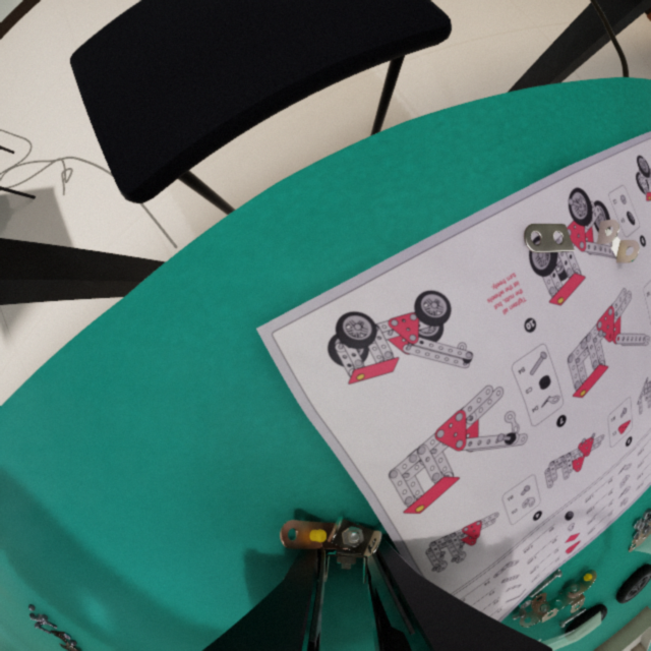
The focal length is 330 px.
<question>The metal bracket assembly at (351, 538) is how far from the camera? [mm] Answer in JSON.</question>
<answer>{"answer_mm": 89}</answer>
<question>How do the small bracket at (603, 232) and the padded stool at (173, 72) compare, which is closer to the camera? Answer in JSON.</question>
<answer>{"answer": "small bracket"}</answer>
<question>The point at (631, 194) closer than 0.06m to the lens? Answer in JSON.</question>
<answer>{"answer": false}</answer>
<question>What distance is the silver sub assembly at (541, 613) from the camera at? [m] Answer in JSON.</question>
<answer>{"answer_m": 0.095}</answer>
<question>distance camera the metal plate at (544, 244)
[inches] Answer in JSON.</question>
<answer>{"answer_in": 3.4}</answer>
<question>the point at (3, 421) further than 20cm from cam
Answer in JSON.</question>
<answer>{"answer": false}</answer>
